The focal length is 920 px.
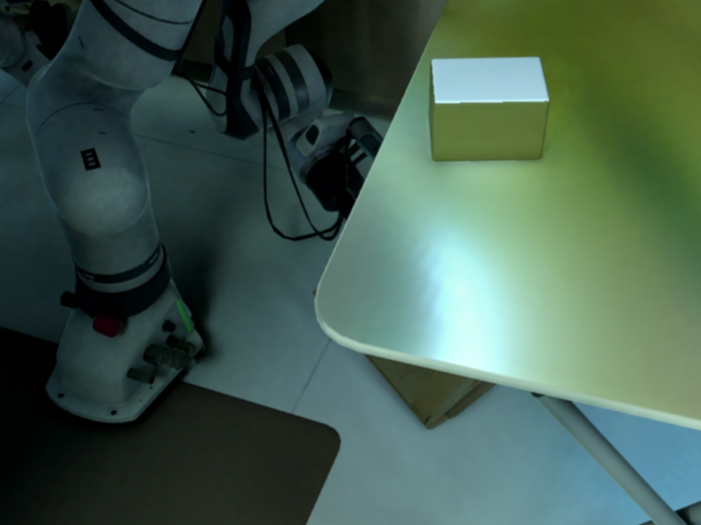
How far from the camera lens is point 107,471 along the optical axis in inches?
46.04

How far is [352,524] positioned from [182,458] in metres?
0.236

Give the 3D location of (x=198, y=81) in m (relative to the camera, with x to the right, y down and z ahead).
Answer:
(-0.291, -0.346, 1.759)

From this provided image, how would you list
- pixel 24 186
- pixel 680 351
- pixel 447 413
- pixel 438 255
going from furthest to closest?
pixel 24 186 > pixel 447 413 > pixel 438 255 > pixel 680 351

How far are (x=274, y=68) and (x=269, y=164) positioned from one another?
308 mm

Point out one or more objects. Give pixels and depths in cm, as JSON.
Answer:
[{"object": "small box", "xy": [517, 107], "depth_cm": 78.8}]

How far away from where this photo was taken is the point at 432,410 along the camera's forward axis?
1197mm

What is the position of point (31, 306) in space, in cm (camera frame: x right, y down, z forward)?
(-47.4, 6.5, 137.4)

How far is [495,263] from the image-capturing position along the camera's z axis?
0.748 metres

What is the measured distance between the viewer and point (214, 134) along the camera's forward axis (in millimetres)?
1644

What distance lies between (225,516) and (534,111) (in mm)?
628

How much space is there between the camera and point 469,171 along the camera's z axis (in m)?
0.826

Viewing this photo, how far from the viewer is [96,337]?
1.173 meters

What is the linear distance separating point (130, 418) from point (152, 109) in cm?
71.1

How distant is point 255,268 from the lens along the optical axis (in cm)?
141.1

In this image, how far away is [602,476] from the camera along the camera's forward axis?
1.141m

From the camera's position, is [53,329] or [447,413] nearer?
[447,413]

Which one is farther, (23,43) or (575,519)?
(23,43)
